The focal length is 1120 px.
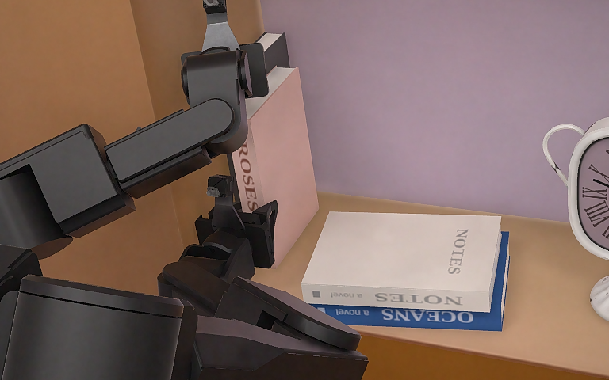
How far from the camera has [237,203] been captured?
1.506 meters

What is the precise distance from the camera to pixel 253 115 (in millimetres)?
1442

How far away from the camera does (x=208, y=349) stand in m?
0.889

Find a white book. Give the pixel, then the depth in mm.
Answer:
[462,247], 1421 mm

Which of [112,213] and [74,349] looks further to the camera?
[112,213]

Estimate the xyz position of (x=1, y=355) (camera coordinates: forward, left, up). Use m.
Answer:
(0.813, 0.221, -0.121)

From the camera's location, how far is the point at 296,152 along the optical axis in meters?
1.579

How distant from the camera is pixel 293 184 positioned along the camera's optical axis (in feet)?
5.173

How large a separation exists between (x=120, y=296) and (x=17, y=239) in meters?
0.501

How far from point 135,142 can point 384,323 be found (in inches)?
15.71

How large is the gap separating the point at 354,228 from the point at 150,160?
351 mm

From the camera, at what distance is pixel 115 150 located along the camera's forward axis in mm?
1250

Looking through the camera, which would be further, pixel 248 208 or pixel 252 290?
pixel 248 208

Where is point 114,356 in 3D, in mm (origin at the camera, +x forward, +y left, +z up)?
(769, 131, -115)

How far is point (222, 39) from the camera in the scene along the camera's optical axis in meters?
1.368

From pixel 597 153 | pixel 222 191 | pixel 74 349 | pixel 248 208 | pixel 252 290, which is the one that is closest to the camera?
pixel 74 349

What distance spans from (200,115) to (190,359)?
437mm

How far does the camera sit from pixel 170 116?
1.262 m
